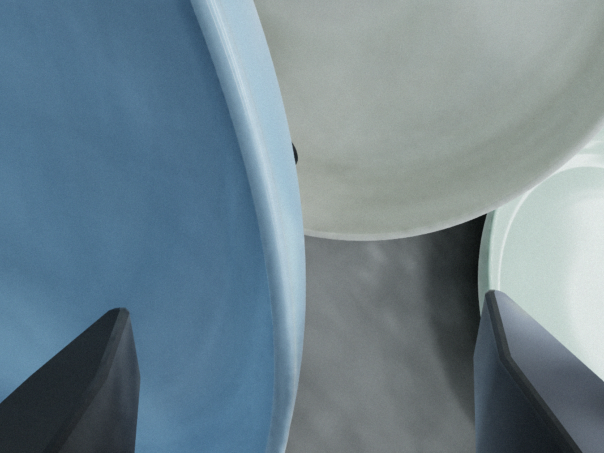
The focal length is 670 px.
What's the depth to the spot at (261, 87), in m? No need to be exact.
0.06 meters
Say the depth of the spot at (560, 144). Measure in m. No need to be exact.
0.17 meters
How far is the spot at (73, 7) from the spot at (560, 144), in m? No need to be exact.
0.13 meters
